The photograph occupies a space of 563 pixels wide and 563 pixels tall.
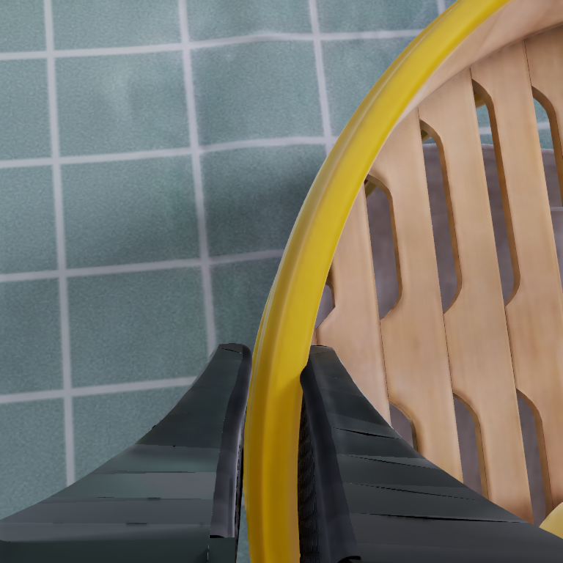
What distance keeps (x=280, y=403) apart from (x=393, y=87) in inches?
2.19

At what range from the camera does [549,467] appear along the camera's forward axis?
14.1 centimetres

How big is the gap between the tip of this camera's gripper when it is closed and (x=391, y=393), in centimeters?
3.4

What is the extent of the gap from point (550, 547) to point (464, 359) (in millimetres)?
90

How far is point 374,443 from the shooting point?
0.081m

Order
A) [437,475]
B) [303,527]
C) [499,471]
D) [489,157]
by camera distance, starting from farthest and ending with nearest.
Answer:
[489,157], [499,471], [303,527], [437,475]

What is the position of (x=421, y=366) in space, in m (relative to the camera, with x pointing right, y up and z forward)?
(0.030, -0.018, 0.143)

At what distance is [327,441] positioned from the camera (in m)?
0.080

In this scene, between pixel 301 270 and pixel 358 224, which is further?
pixel 358 224

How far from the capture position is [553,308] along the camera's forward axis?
0.147m

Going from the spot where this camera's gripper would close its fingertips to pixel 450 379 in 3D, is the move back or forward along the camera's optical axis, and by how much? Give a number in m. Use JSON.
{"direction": "forward", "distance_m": 0.023}

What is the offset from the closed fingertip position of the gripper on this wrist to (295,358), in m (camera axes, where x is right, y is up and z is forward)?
(0.004, 0.008, -0.018)

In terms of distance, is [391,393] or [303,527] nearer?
[303,527]

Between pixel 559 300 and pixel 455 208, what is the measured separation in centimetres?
3.1

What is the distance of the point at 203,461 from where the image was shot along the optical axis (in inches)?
2.84

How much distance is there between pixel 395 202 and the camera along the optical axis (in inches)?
5.87

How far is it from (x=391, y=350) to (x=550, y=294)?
0.038m

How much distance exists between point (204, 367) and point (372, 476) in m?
0.039

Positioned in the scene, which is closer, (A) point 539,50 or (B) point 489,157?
(A) point 539,50

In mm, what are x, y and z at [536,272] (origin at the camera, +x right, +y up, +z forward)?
(57, 2, 148)

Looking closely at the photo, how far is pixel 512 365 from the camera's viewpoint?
0.144 metres

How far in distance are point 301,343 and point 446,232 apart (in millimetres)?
129

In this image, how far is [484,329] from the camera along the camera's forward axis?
145 millimetres

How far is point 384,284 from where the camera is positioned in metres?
0.214

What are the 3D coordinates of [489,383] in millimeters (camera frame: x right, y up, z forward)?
(45, -22, 144)

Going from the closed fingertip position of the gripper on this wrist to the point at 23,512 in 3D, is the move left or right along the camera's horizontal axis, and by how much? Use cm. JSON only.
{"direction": "left", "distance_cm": 2.1}

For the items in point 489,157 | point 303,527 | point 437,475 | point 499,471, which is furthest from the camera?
point 489,157
